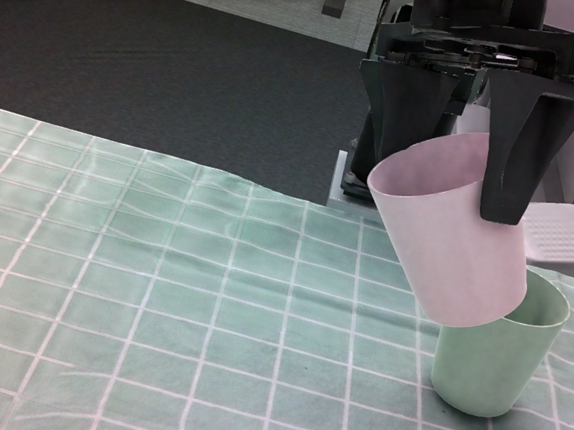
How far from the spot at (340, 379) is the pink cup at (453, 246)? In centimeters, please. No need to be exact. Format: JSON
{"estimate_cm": 20}

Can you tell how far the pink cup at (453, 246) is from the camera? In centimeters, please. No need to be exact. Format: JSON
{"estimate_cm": 54}

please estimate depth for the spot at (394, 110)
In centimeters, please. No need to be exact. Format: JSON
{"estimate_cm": 59}

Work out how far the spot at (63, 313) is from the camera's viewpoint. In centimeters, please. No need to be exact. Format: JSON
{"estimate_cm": 70}

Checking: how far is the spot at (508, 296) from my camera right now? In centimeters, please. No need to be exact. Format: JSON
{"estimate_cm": 56}

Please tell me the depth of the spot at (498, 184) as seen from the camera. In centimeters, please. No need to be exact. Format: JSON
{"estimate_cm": 52}

